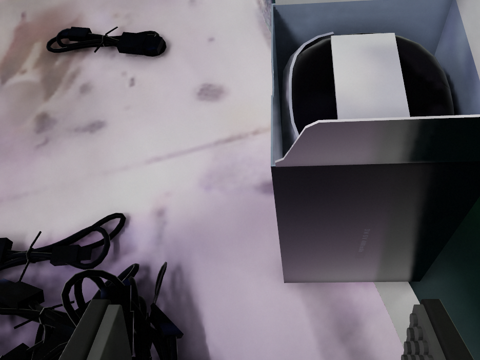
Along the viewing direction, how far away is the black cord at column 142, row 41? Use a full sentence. From where the picture was taken, the black cord at column 142, row 41 is about 320 millimetres away.
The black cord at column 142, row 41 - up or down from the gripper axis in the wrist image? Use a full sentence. For the jaws to point directly at the black cord at column 142, row 41, the camera frame direction is up.
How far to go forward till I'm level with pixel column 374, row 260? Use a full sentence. Pixel column 374, row 260 lies ahead of the gripper tips, along the gripper axis, by 66 millimetres.
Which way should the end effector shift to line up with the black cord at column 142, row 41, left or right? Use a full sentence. Relative to my fingers, the black cord at column 142, row 41 is on my left.
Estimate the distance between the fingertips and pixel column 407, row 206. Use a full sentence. The distance from the fingertips to pixel column 407, row 206 is 63 millimetres.
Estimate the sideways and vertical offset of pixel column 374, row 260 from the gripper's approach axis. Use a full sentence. The in-plane displacement from the gripper axis to pixel column 374, row 260 amounts to 48 millimetres right and 40 millimetres down.
